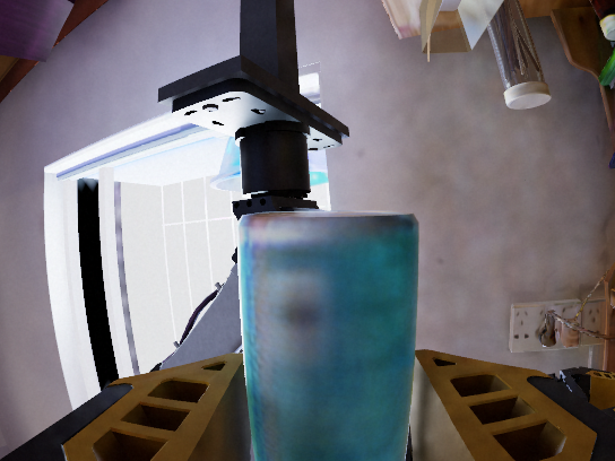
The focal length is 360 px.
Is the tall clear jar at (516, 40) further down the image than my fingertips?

no

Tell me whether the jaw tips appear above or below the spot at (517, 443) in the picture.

above

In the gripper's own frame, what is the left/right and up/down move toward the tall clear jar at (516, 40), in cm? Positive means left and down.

-22.4, -13.4

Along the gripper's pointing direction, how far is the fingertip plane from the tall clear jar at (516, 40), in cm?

33.0

